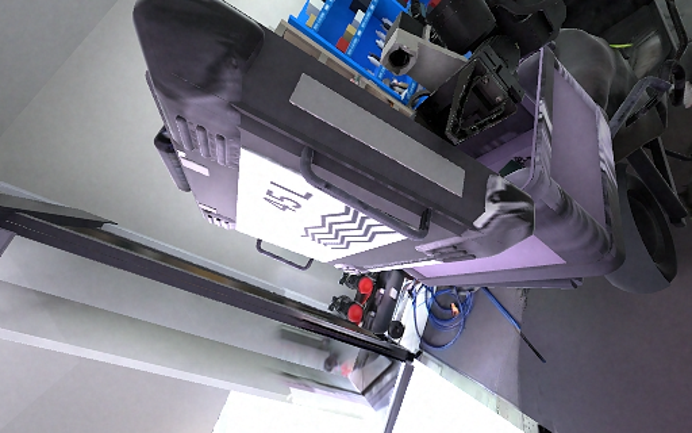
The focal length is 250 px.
- Which is farther out, the box lid at (219, 108) or pixel (412, 203)?
- pixel (412, 203)
- Is the distance from the camera to pixel (648, 2) greater than the distance to pixel (402, 27)? Answer yes or no.
- yes
- From where the camera is, is pixel (619, 112) the more distant one compared to pixel (357, 206)? Answer yes or no.
- yes
- How much distance separates the camera from pixel (449, 204) in cm? Roughly is fine.
- 23 centimeters
- So how far away from us is pixel (43, 242) in this picture in cm? Roughly is fine.
- 113 centimeters
- Distance of pixel (357, 206) relative to the box lid at (219, 108) in cm? Roughly is fine.
- 12 centimeters
